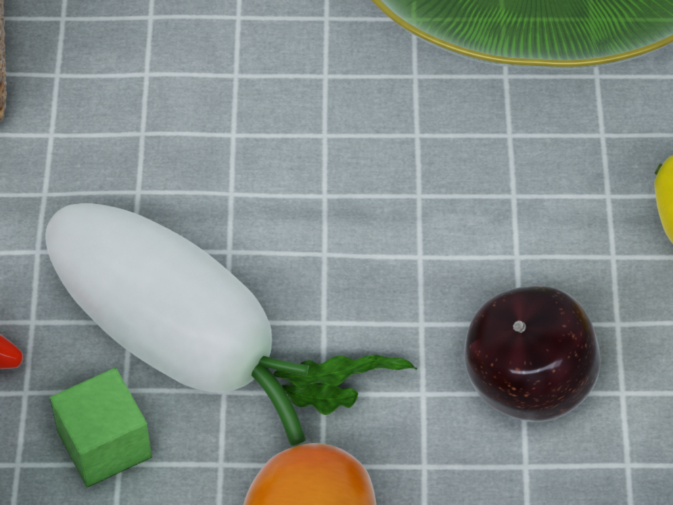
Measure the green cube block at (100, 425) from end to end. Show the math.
Physical size ~ 4.7 cm
Endpoints: (81, 382), (122, 471)
Size in the image = sqrt((122 - 81)**2 + (471 - 382)**2) = 98 px
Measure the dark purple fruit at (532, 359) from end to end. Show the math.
Physical size ~ 6.3 cm
Endpoints: (515, 288), (548, 420)
Size in the image = sqrt((548 - 515)**2 + (420 - 288)**2) = 136 px
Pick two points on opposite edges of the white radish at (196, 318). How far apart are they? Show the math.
Physical size ~ 16.7 cm
Endpoints: (45, 235), (352, 405)
Size in the image = sqrt((352 - 45)**2 + (405 - 235)**2) = 351 px
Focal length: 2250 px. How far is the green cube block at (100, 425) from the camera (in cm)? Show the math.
Depth = focal length * physical size / size in the image = 2250 * 4.7 / 98 = 107.9 cm
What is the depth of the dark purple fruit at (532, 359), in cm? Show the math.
Depth = focal length * physical size / size in the image = 2250 * 6.3 / 136 = 104.2 cm
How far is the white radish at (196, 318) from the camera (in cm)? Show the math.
Depth = focal length * physical size / size in the image = 2250 * 16.7 / 351 = 107.1 cm
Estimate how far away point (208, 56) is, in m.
1.18
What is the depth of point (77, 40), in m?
1.19
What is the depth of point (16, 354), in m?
1.07
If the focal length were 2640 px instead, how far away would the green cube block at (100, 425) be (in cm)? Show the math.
Depth = focal length * physical size / size in the image = 2640 * 4.7 / 98 = 126.6 cm
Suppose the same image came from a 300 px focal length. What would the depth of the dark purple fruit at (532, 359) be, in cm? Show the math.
Depth = focal length * physical size / size in the image = 300 * 6.3 / 136 = 13.9 cm
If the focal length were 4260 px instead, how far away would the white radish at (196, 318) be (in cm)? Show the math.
Depth = focal length * physical size / size in the image = 4260 * 16.7 / 351 = 202.7 cm
